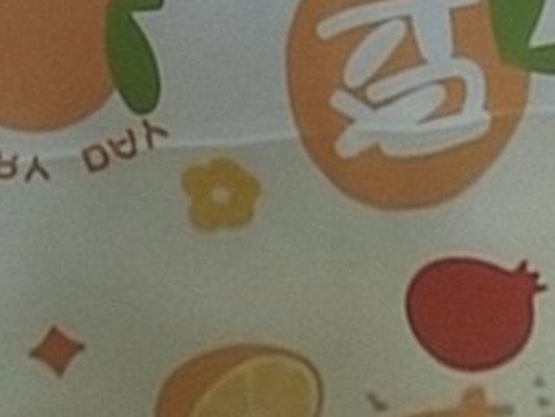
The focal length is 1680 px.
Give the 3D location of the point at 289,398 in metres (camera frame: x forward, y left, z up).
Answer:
(0.892, -0.006, -0.100)

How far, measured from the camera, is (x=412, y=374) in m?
0.880

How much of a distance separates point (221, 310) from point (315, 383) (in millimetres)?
64

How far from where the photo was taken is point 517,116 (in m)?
0.828

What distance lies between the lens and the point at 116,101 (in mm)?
834

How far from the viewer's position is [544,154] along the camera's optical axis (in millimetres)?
835

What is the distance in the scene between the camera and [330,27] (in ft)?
2.659

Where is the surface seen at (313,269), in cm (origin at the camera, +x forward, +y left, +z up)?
(86.2, -1.8, -3.1)

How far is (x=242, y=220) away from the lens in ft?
2.809

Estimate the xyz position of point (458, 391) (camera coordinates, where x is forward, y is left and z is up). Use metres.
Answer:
(0.881, -0.094, -0.095)

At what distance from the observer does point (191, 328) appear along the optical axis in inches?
34.53

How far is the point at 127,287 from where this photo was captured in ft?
2.857

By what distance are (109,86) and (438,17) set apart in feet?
0.544

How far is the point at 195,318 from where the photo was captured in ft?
2.871

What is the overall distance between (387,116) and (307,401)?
0.543 ft
